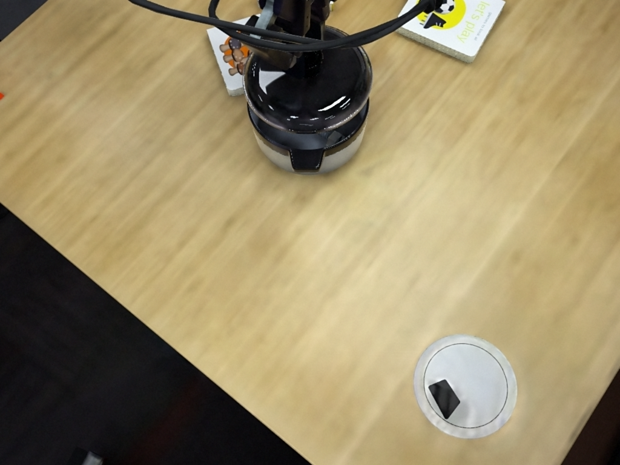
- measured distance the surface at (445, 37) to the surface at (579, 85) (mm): 157
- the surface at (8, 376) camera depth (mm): 1465
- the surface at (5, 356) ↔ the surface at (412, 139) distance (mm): 1235
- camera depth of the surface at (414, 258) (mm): 617
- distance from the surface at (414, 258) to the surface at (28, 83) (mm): 479
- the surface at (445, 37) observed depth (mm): 700
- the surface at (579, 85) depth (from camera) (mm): 686
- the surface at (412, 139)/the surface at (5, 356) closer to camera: surface at (412, 139)
